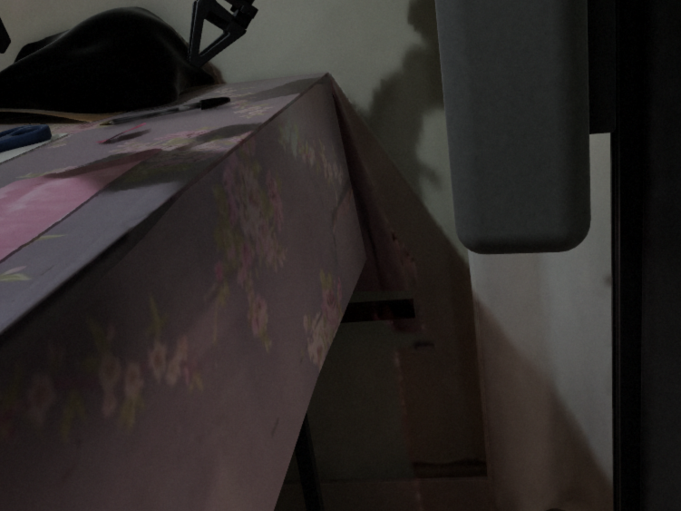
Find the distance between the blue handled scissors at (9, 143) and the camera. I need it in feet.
The depth is 2.8 ft.
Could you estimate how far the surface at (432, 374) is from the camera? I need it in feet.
Estimated at 4.6 ft.
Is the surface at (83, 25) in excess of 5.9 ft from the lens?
No
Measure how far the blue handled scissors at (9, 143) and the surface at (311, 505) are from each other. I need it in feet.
3.1 ft
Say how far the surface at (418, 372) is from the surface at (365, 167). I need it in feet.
approx 1.4 ft
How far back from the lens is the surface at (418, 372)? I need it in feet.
Around 4.6 ft.
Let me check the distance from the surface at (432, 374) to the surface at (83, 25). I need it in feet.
2.8 ft
